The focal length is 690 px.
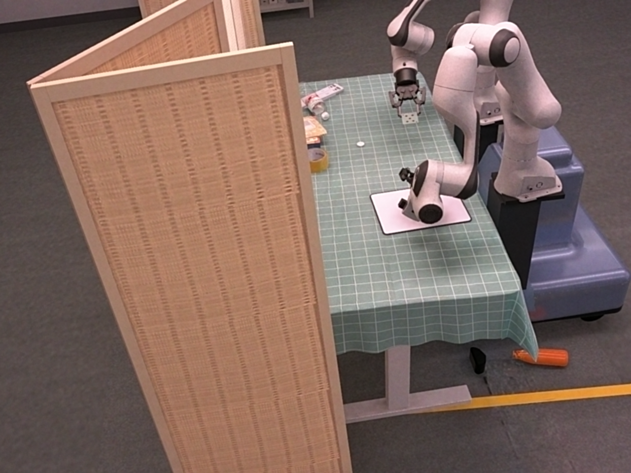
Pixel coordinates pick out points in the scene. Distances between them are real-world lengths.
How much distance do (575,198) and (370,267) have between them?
970mm

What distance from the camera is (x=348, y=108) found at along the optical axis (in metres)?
2.910

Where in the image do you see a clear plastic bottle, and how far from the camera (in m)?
[308, 92], 2.882 m

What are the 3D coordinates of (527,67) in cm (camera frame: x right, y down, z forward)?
(62.3, -49.7, 203.7)

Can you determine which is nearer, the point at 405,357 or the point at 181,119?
the point at 181,119

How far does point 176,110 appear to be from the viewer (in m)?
1.260

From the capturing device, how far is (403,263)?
2.161 metres

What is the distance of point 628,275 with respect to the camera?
2.683 m

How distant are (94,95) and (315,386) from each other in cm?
96.3

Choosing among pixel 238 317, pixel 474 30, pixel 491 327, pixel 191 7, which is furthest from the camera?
pixel 491 327

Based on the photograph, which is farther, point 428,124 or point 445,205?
point 428,124

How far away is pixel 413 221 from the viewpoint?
7.567ft

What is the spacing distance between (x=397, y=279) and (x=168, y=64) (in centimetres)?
112.6

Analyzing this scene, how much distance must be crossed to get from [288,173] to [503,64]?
829 mm

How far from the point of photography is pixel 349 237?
7.471 ft

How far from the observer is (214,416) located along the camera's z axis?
1.830 metres

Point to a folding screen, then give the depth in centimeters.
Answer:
(214,285), 153.4 centimeters

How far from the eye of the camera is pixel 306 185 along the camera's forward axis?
141.4cm

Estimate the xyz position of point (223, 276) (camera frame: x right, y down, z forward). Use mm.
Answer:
(-203, 88, 1523)
